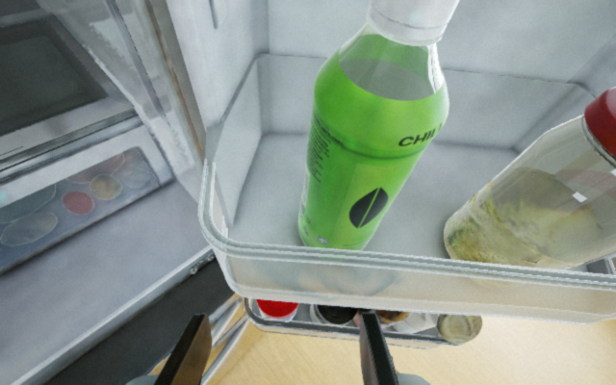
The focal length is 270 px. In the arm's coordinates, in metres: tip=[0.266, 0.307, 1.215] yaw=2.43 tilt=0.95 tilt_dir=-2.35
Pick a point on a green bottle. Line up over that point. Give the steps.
Green bottle: pixel (379, 138)
Going straight down, the gripper lands at: (279, 365)
Error right in the picture ≈ 0.035 m
Error up in the picture ≈ 0.056 m
Picture right, in the arm's axes = (cos(yaw), sin(yaw)) = (cos(2.43), sin(2.43)) = (-0.757, 0.653)
Picture up, in the arm's axes = (-sin(yaw), cos(yaw)) = (-0.653, -0.757)
Move = error right · picture right + error up · picture up = 0.035 · (-0.757, 0.653) + 0.056 · (-0.653, -0.757) = (-0.063, -0.020) m
Target = tip + move = (0.266, 0.307) + (-0.063, -0.020) = (0.203, 0.287) m
Length of the move = √((-0.063)² + (-0.020)²) = 0.066 m
Lined up before the move (within 0.02 m)? 0.066 ≥ 0.02, so no
